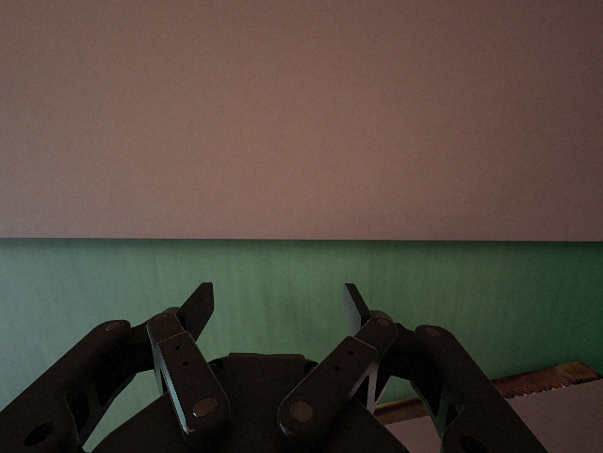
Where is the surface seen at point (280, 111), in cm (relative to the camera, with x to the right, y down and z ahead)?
(-1.6, -7.8, 15.3)

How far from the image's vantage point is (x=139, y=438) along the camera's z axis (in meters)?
0.055

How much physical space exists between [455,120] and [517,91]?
41mm

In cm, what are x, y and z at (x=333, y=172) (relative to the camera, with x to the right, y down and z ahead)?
(2.1, -3.9, 16.4)

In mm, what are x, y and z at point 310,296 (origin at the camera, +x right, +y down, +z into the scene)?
(6, 64, 207)

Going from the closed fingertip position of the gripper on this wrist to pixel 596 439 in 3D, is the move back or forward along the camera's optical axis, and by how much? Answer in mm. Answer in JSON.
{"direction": "forward", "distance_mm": 67}

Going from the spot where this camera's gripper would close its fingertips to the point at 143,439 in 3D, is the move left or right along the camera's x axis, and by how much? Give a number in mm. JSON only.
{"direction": "left", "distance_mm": 24}

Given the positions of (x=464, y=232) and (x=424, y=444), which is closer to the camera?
(x=464, y=232)

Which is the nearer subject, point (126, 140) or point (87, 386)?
point (87, 386)

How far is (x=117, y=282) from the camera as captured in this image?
195 mm

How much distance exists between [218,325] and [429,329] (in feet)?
0.592

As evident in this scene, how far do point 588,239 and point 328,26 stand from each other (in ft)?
0.790

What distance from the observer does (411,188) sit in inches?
6.66

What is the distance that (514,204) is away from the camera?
6.91 inches

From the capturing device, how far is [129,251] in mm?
189

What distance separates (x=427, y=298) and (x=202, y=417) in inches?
8.23

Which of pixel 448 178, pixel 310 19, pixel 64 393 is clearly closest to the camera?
pixel 64 393

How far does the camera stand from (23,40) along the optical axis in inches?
5.27

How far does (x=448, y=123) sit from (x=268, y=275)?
17.6cm

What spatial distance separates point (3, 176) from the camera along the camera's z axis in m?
0.151

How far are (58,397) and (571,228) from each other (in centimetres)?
29.9

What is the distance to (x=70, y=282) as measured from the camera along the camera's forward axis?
0.192m

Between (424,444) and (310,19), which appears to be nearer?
(310,19)

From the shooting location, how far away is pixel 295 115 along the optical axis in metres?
0.154

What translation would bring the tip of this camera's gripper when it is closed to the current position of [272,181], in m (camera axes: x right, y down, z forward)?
(-0.005, -0.076, 0.002)

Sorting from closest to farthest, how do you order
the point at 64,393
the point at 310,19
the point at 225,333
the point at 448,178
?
the point at 64,393, the point at 310,19, the point at 448,178, the point at 225,333

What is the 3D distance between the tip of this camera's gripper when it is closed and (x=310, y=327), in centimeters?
7.7
